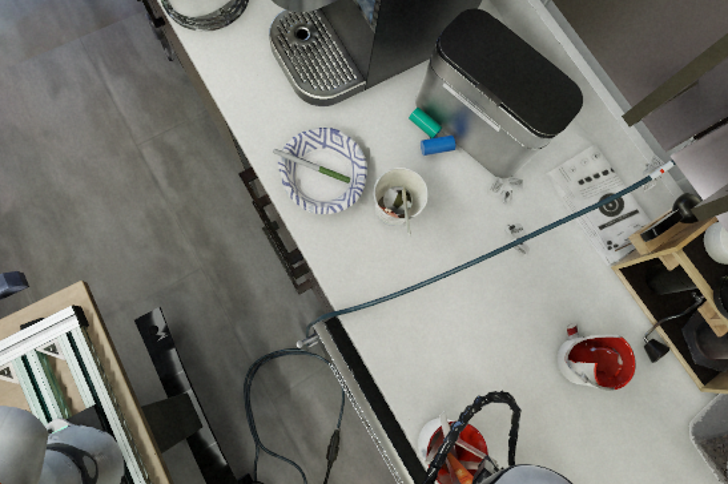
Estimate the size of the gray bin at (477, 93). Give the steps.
Real size ≈ 23.4 cm
Opposite edges: (435, 44), (549, 141)
Apparent size = √((549 - 435)² + (141 - 44)²) = 150 px
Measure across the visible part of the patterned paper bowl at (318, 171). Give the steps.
Real size ≈ 15.2 cm
Opposite edges: (282, 182), (365, 159)
Apparent size = √((365 - 282)² + (182 - 159)²) = 86 px
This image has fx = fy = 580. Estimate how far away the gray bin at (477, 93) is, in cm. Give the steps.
Distance = focal length · real size / apparent size = 580 · 23.4 / 150 = 90.5 cm
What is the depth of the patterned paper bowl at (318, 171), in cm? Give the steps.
Distance = focal length · real size / apparent size = 580 · 15.2 / 86 = 102.5 cm
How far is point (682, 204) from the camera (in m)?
0.930
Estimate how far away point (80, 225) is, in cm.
180.3
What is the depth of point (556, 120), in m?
0.894
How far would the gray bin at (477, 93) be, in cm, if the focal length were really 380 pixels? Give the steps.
Distance = focal length · real size / apparent size = 380 · 23.4 / 150 = 59.3 cm
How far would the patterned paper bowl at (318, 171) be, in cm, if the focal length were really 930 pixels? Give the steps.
Distance = focal length · real size / apparent size = 930 · 15.2 / 86 = 164.4 cm
